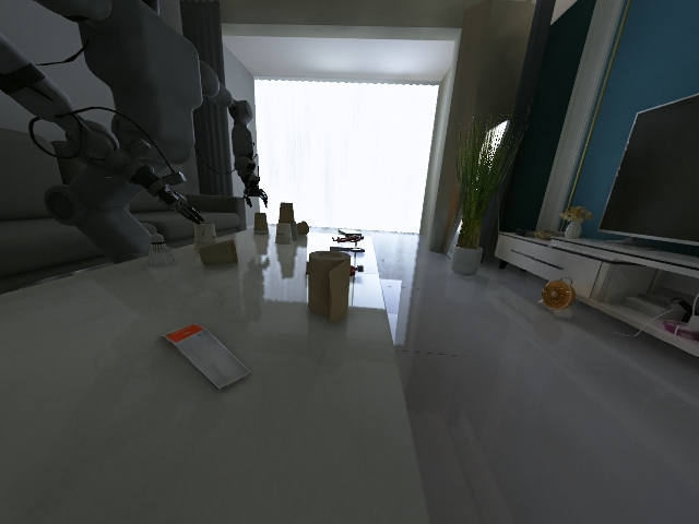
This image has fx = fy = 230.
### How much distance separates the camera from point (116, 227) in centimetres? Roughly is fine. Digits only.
94

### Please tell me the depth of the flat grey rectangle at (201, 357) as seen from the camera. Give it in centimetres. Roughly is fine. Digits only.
28

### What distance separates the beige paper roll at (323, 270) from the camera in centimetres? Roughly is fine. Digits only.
38

